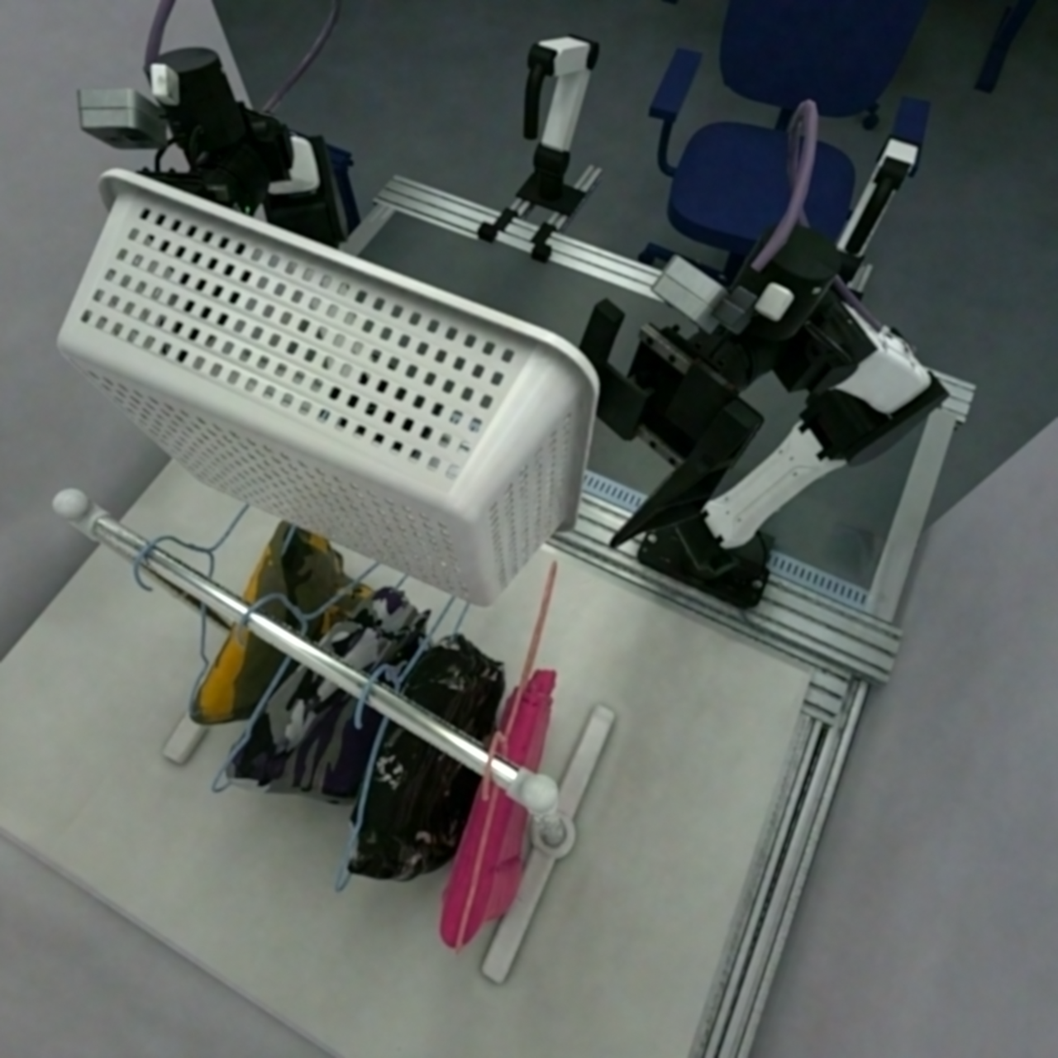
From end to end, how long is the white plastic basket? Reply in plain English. The length of the white plastic basket is about 13.7 in.
